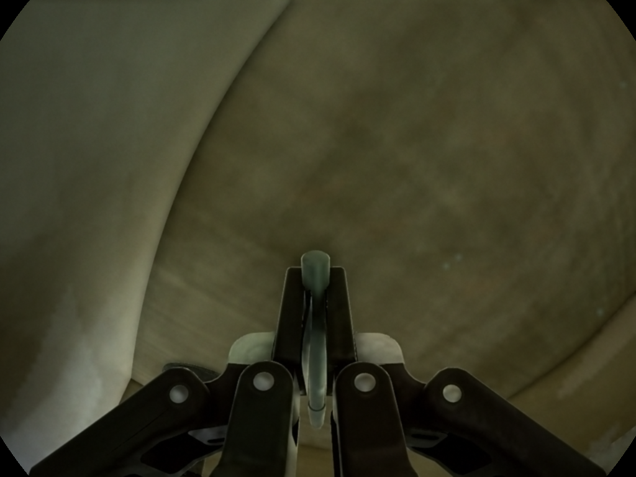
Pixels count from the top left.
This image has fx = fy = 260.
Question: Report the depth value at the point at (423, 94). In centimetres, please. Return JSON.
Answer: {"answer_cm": 7}

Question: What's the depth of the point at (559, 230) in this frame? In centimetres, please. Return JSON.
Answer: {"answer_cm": 9}

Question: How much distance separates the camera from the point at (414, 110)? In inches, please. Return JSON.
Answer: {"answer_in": 3}

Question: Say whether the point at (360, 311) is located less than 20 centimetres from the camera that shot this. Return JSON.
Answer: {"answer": true}

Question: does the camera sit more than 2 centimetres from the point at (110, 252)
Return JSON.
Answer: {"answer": true}

